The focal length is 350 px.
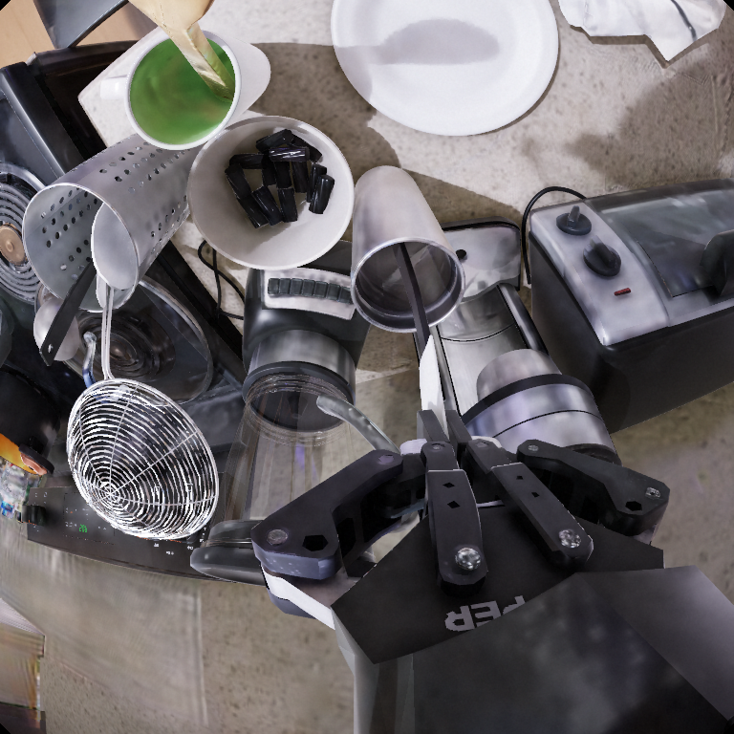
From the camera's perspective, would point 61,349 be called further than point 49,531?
No

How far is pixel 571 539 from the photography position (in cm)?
6.4

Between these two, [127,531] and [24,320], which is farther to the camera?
[24,320]

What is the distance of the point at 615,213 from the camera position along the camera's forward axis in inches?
11.75

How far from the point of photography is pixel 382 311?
0.272 meters

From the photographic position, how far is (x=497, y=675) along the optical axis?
1.11 inches

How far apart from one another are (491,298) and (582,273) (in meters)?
0.169

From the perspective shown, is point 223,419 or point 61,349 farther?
point 223,419

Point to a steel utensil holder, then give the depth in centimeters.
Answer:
(161, 187), 22.8 centimeters

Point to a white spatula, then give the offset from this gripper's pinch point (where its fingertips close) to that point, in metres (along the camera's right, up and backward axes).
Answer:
(431,362), offset (-0.002, 0.032, -0.004)

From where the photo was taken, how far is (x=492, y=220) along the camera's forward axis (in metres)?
0.376

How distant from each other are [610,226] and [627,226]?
2.1 cm

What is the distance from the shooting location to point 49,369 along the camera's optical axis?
47.9 centimetres

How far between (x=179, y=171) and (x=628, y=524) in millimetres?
374

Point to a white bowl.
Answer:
(289, 241)

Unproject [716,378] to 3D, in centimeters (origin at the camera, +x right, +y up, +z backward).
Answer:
(46.4, -1.6, -30.4)

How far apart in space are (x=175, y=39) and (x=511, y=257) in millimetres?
414

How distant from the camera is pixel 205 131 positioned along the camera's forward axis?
0.653ft

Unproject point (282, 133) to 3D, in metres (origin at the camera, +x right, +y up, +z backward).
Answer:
(-0.079, 0.218, -0.273)

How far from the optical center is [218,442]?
0.484 meters
